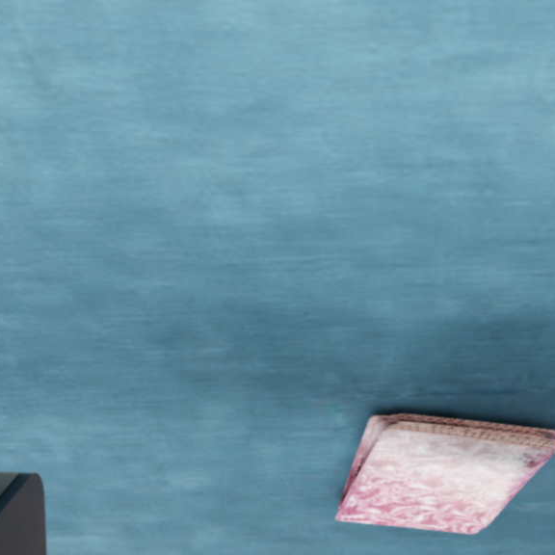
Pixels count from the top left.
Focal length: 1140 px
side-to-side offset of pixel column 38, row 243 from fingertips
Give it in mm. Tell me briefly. Best guess: 91 mm to the left.
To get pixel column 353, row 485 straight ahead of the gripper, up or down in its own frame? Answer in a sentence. You'd move down.
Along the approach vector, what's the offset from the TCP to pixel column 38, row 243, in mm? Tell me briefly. Close to 151 mm.
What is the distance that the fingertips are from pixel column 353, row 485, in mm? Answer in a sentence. I estimate 265 mm.
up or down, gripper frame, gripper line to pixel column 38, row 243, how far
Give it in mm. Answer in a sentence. Nudge it 11 mm up.
